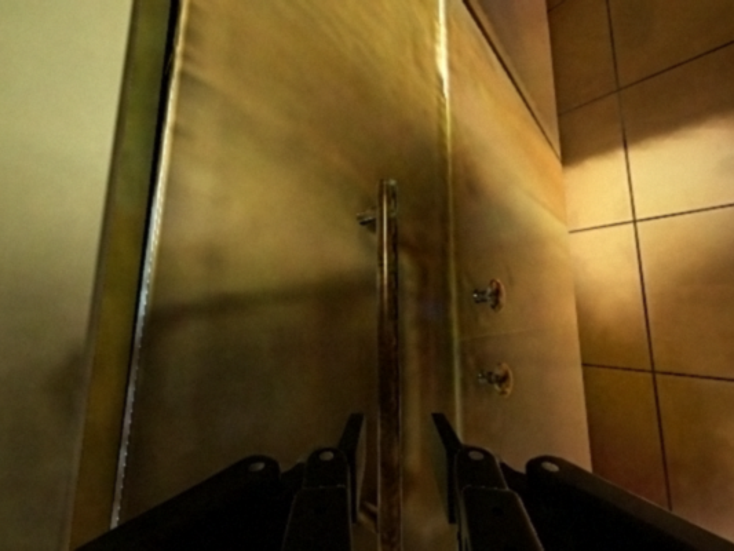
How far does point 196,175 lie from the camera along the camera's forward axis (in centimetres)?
11.4

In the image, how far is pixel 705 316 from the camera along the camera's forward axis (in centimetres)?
53.4

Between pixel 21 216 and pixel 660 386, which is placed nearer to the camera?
pixel 21 216

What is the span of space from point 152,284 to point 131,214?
1.27 inches

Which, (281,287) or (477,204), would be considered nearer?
(281,287)

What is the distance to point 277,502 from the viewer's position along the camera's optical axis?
7.3cm

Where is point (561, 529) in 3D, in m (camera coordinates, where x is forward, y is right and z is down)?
(0.065, 0.048, 0.063)

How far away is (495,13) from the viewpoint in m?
0.40

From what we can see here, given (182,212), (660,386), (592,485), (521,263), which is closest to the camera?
(592,485)

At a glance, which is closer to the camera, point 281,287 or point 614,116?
point 281,287

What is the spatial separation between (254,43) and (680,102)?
955 mm

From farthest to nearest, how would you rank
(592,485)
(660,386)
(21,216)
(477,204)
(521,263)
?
(660,386), (521,263), (477,204), (21,216), (592,485)

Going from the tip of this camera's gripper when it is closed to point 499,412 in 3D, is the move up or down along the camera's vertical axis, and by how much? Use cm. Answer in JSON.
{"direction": "down", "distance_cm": 7.2}

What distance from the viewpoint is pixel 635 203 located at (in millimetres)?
633

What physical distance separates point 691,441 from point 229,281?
921mm

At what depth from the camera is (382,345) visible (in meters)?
0.14

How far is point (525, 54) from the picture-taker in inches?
19.75

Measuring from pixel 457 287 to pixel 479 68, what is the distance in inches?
11.54

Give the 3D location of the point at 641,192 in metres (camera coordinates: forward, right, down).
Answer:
(0.627, 0.674, -0.205)

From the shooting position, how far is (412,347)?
19.4 centimetres

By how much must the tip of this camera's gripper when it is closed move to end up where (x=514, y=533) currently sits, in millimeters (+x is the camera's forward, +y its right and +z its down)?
(-78, 12, -27)

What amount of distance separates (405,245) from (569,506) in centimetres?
15.9

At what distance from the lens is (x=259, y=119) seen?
0.440 ft

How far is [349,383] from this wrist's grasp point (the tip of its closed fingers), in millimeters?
39

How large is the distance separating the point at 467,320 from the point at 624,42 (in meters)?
0.98

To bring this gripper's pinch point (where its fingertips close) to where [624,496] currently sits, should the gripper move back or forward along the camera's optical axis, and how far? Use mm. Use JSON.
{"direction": "back", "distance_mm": 65}

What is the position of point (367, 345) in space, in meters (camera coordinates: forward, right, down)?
(0.165, 0.001, 0.041)
